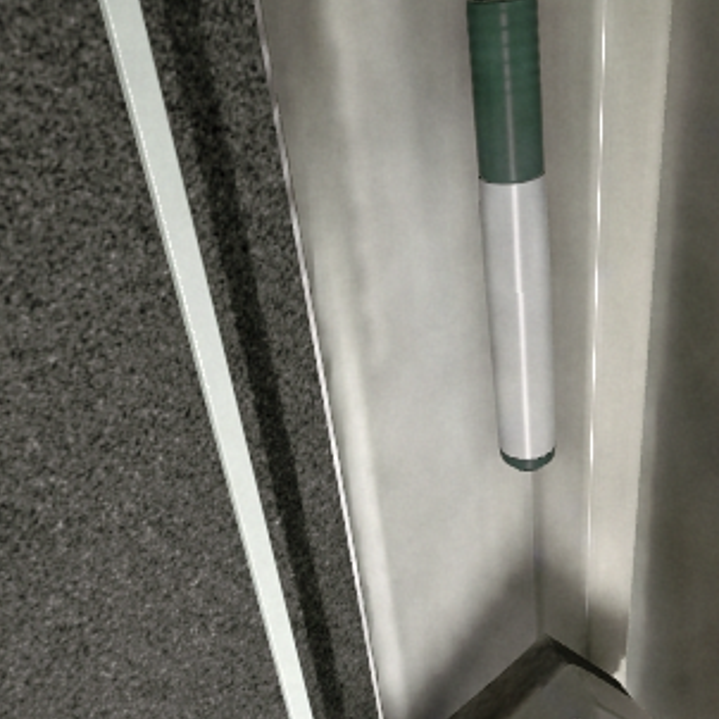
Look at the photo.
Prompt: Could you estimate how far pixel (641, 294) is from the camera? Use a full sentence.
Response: The distance between the lens and pixel (641, 294) is 22 centimetres.

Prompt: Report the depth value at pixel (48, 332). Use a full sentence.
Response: The camera's distance to pixel (48, 332) comes out to 85 centimetres.

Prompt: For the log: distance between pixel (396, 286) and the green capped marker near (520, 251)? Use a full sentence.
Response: Taking depth into account, pixel (396, 286) and the green capped marker near (520, 251) are 3 centimetres apart.

